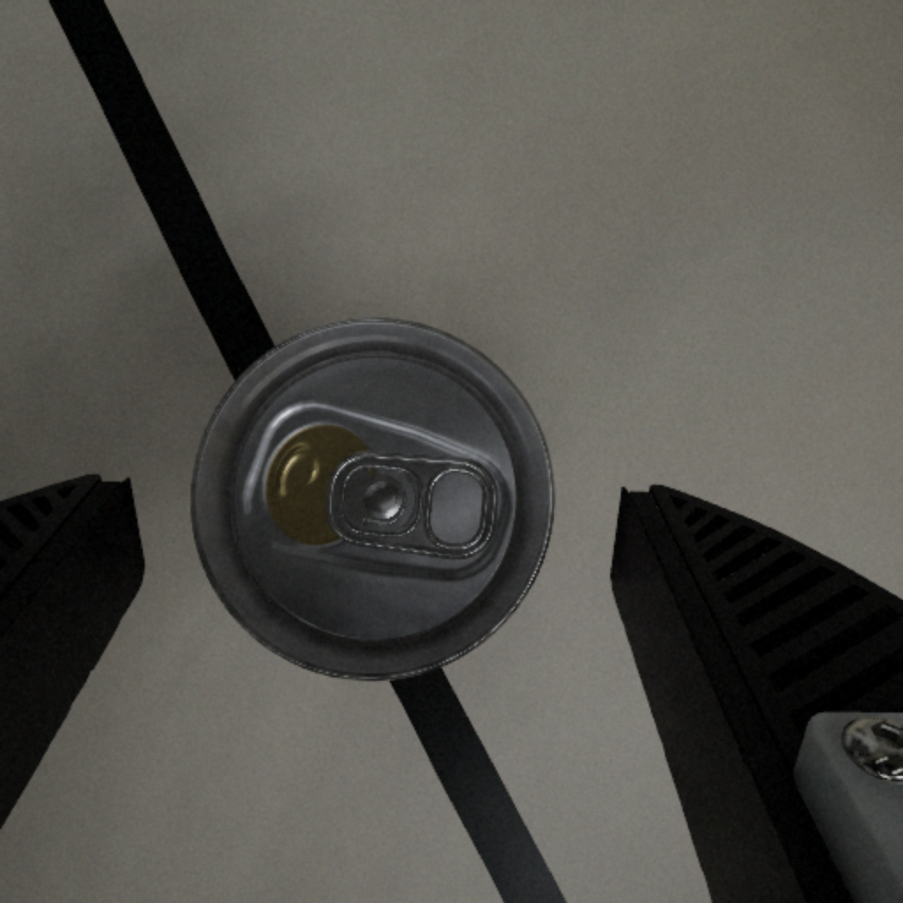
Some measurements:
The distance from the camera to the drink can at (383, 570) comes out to 11cm.
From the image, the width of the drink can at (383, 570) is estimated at 5cm.
